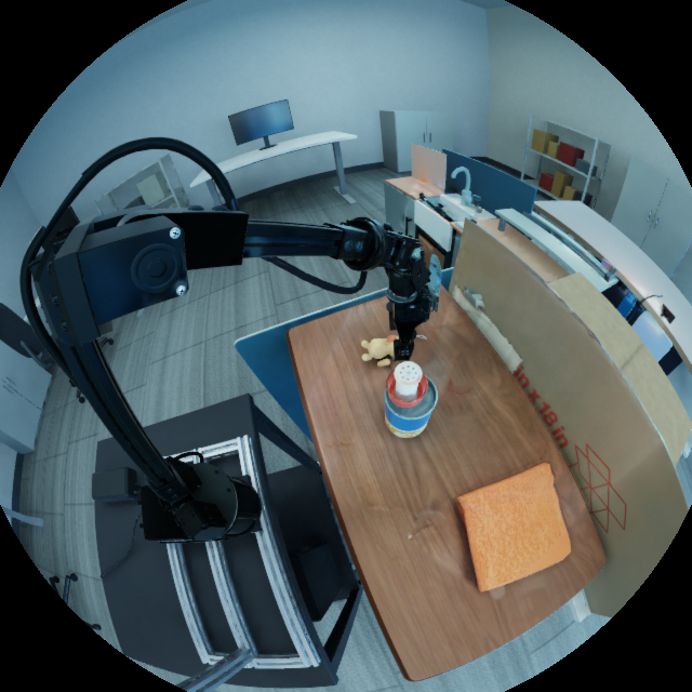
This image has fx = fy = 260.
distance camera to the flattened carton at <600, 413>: 203 mm
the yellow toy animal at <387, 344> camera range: 411 mm
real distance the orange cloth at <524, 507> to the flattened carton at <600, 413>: 156 mm
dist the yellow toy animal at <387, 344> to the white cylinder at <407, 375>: 153 mm
